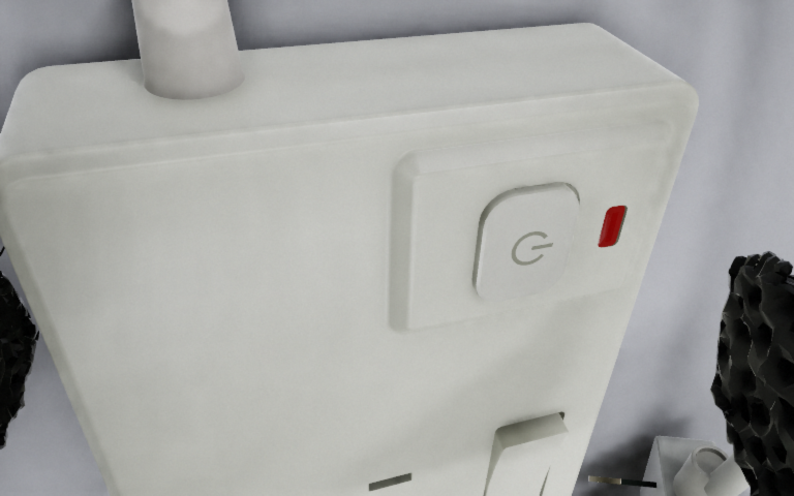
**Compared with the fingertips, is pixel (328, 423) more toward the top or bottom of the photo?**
bottom

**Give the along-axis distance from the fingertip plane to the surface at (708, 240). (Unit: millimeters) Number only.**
56

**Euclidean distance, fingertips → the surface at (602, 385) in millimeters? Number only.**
55

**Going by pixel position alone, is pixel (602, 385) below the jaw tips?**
yes

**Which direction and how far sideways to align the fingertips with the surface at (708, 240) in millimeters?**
right: 74

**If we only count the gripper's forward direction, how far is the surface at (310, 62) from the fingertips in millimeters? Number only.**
17

